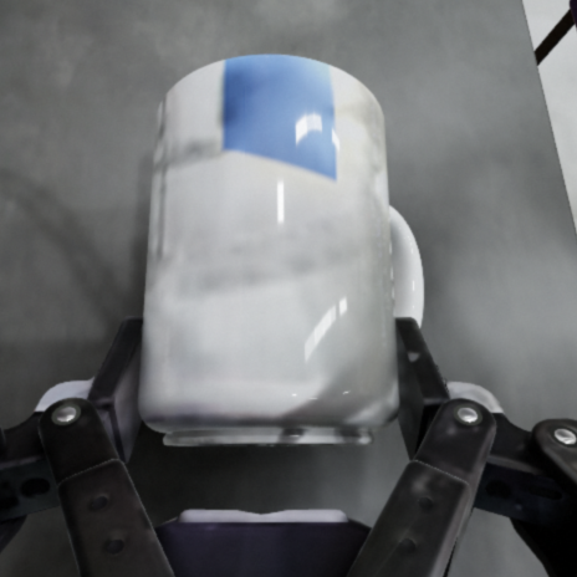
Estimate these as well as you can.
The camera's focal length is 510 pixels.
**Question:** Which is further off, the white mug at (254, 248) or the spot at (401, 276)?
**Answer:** the spot at (401, 276)

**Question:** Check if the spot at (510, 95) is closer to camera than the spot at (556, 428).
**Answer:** no

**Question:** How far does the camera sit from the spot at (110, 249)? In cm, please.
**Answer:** 20.0cm

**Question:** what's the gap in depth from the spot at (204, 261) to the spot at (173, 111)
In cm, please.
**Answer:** 2.1cm

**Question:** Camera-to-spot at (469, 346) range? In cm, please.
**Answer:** 21.3cm

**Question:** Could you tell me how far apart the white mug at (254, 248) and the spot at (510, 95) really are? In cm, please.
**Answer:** 19.6cm

